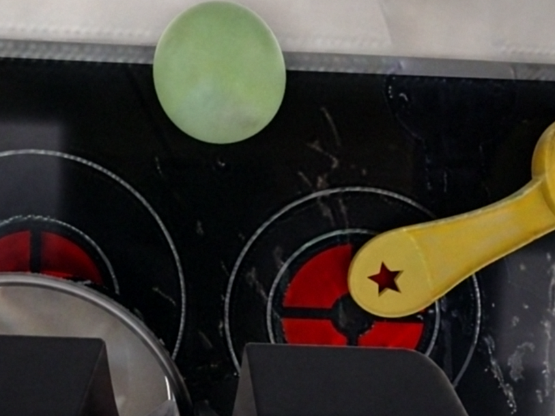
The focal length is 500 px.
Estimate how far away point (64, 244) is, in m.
0.176
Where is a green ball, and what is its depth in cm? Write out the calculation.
Position in the image: (236, 94)
Edges: (196, 3), (241, 140)
Span in pixels = sqrt((241 - 196)**2 + (140 - 3)**2) = 144 px
True span ~ 4.0 cm
Depth = focal length * true span / span in pixels = 500 * 4.0 / 144 = 13.9 cm
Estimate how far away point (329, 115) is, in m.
0.174
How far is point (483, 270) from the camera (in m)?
0.177
